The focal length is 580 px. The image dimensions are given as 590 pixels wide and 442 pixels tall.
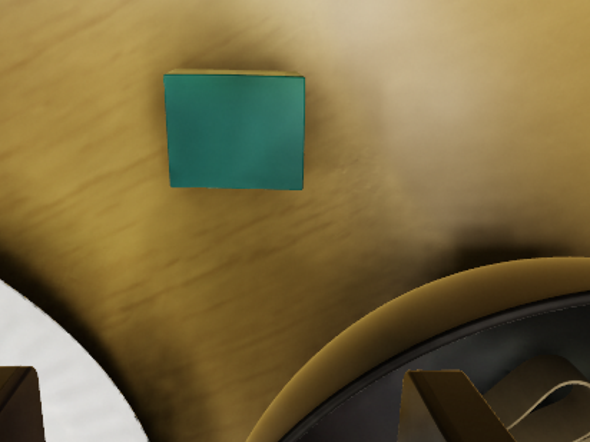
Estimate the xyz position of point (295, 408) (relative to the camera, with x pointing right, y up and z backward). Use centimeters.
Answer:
(0.0, -3.5, -11.0)

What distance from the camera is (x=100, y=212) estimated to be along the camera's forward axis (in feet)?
0.522

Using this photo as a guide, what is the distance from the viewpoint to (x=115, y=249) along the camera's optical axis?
0.162 metres

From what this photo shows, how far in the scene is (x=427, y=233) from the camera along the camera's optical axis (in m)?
0.168

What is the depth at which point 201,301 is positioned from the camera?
168mm

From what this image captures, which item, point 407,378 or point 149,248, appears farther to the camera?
point 149,248

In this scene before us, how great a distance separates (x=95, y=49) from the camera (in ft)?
0.484

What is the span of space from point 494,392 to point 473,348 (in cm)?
1.6

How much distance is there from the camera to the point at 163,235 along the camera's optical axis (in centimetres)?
16.2

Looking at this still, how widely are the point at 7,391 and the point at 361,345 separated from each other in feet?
0.224

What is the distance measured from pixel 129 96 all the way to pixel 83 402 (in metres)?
0.086

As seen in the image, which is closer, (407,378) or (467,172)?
(407,378)

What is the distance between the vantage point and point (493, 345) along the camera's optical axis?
0.170 metres

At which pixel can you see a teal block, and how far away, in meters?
(265,128), 0.133 meters

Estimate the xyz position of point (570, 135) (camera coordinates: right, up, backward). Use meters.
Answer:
(0.074, 0.023, -0.163)

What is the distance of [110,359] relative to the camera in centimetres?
17.1

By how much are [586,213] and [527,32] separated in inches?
2.10
